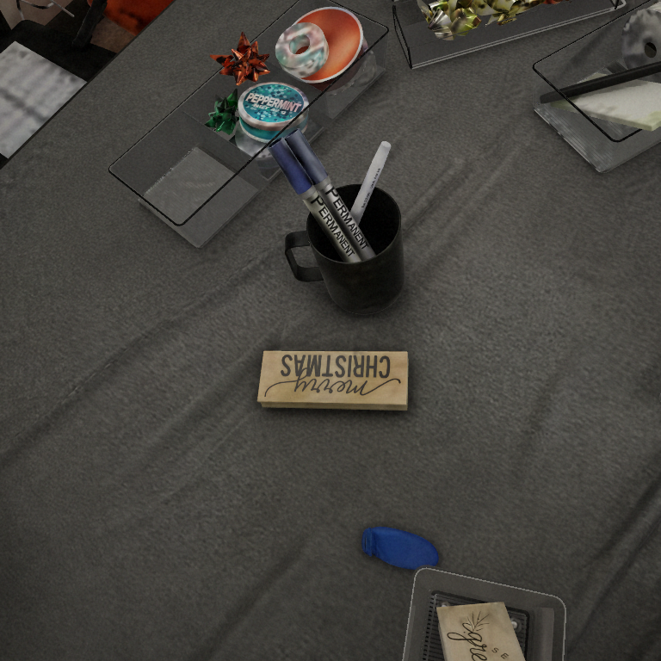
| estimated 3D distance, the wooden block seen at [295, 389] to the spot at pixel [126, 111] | 46.9 centimeters |
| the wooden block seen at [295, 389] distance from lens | 53.3 centimeters |
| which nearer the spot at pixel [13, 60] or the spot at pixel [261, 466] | the spot at pixel [261, 466] |
